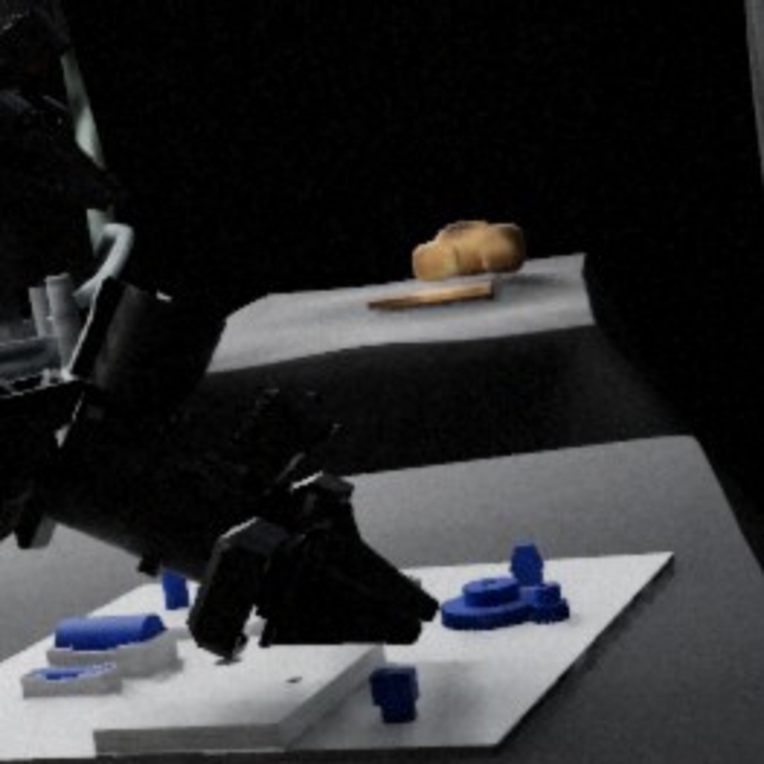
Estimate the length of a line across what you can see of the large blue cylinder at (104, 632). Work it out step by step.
Physical span ≈ 6.4 cm
Endpoints: (55, 635), (165, 629)
Span in the image = √((165 - 55)² + (635 - 629)²) = 110 px
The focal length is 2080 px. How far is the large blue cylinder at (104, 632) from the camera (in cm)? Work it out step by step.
Depth = focal length · physical span / span in the image = 2080 · 6.4 / 110 = 121.0 cm
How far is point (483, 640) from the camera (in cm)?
117.4
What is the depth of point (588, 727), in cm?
100.5
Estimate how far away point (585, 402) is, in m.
2.538
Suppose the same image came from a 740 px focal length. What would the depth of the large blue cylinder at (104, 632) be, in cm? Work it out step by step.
Depth = focal length · physical span / span in the image = 740 · 6.4 / 110 = 43.1 cm
